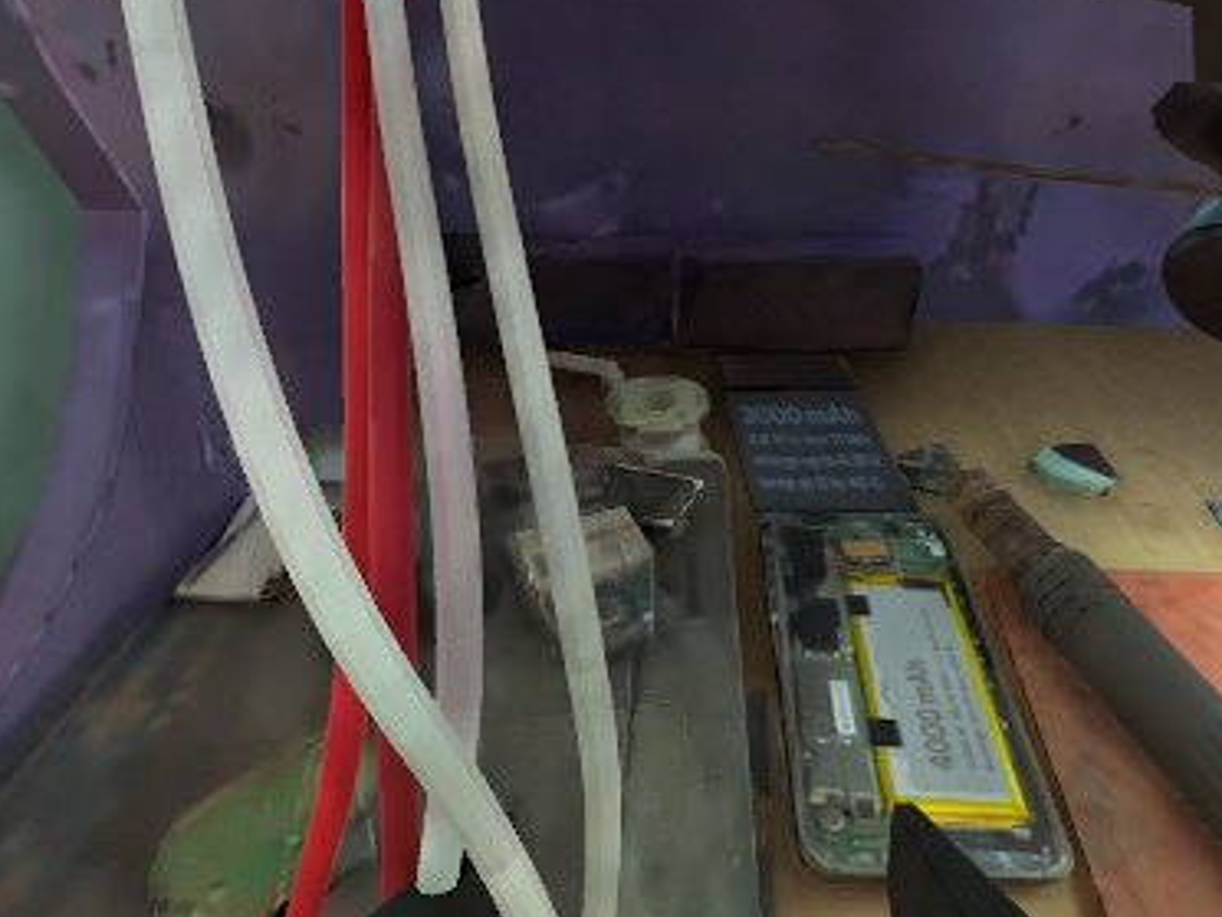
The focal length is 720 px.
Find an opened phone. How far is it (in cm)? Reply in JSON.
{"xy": [895, 688], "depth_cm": 24.8}
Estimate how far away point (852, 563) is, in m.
0.299
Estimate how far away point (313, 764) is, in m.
0.192
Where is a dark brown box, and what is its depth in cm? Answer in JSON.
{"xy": [773, 281], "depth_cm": 42.9}
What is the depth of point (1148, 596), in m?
0.291
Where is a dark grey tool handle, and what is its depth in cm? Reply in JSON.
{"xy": [1069, 609], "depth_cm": 25.2}
